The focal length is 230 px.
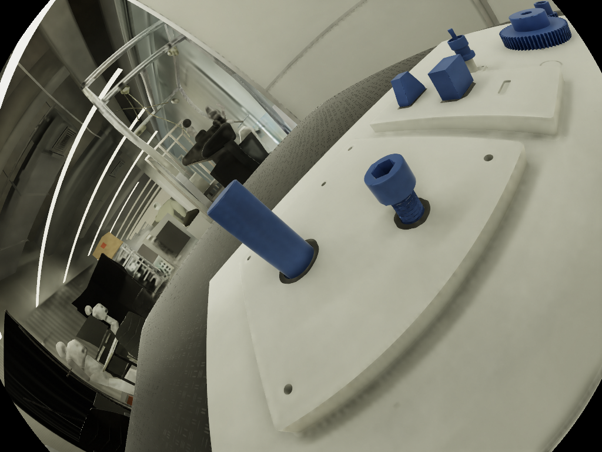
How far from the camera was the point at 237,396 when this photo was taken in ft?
0.245

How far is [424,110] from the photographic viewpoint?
0.099 m

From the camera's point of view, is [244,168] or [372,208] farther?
[244,168]

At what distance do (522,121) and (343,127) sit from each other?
200mm

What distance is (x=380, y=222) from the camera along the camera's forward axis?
0.074 m

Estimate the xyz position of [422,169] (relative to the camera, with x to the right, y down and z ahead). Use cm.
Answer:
(4.3, -2.0, 7.4)

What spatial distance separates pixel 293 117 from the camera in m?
1.019

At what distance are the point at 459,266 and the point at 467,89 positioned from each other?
10.1cm

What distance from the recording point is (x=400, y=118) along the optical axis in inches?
4.45

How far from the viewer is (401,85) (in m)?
0.110

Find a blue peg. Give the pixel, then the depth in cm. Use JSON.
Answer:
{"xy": [271, 243], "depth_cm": 8.0}

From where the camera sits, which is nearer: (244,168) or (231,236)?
(231,236)

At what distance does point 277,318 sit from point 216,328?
6.9 centimetres

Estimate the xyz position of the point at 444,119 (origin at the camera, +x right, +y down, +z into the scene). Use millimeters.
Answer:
(66, -49, 85)

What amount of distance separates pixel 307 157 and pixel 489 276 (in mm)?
228

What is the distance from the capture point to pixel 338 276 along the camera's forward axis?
0.236 ft

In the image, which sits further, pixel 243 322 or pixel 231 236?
pixel 231 236

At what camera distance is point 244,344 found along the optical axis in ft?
0.317

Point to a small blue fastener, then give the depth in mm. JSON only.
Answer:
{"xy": [385, 184], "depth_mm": 54}
